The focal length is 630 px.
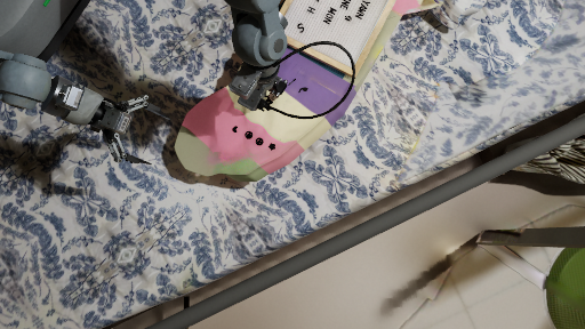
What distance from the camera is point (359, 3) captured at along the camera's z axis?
1.493 meters

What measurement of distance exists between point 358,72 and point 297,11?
203mm

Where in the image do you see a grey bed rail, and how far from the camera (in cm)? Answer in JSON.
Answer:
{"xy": [533, 234], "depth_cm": 139.8}

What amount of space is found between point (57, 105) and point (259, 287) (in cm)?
50.7

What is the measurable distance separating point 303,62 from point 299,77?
3.9 cm

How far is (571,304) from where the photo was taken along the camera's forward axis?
5.648 ft

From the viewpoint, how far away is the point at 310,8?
4.889 ft

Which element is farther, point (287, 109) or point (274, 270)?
point (287, 109)

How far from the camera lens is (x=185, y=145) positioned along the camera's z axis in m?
1.506

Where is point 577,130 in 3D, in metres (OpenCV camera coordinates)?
(0.501, -0.059, 1.113)

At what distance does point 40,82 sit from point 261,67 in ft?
1.322

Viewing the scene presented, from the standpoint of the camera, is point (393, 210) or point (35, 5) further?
point (35, 5)

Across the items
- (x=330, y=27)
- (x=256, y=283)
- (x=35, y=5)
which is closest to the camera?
(x=256, y=283)

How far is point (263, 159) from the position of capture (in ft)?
4.779

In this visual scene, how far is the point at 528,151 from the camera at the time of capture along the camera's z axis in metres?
1.105

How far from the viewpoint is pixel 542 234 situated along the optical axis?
1350 millimetres

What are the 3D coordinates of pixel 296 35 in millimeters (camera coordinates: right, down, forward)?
(9, -301, 1481)

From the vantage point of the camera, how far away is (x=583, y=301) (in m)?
1.721
